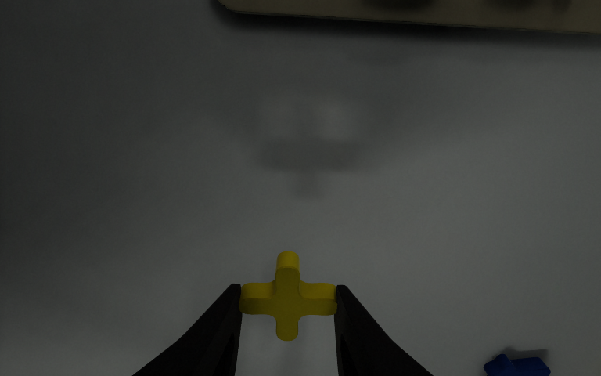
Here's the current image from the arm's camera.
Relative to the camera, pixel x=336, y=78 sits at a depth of 12.3 centimetres.
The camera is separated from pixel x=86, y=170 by 13.3 centimetres.
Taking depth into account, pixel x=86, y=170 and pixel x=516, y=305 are 22.2 centimetres apart.
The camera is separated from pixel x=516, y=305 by 16.7 centimetres.
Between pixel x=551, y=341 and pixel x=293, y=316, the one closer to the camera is pixel x=293, y=316.
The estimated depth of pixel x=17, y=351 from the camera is 16.9 centimetres.
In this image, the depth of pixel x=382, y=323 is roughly 16.9 centimetres.
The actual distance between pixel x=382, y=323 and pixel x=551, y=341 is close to 10.0 centimetres.
